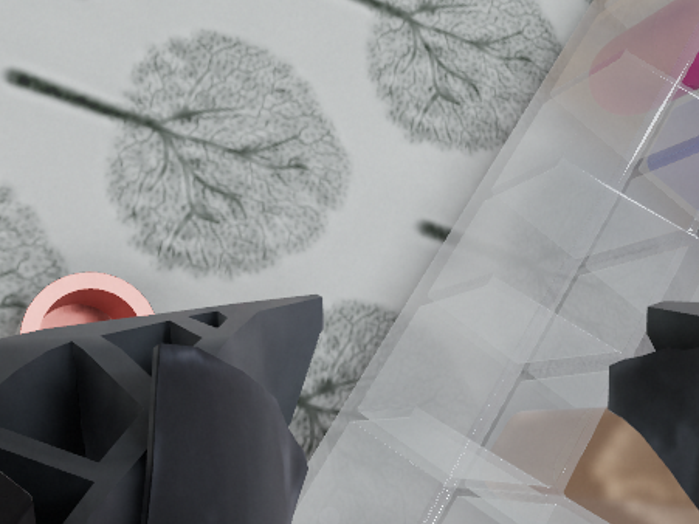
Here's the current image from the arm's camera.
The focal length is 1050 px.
Operator: between point (x=206, y=75) and point (x=581, y=501) which is further from camera
Robot: It would be point (x=206, y=75).
Operator: Which is more close to camera, point (x=79, y=465) or point (x=327, y=106)?
Robot: That would be point (x=79, y=465).
Operator: Need to know the nearer one: point (x=595, y=433) or point (x=273, y=220).
Robot: Point (x=595, y=433) is nearer the lens.
Operator: How far away does point (x=368, y=301) sit from the point where this was shot?
Robot: The depth is 220 mm.
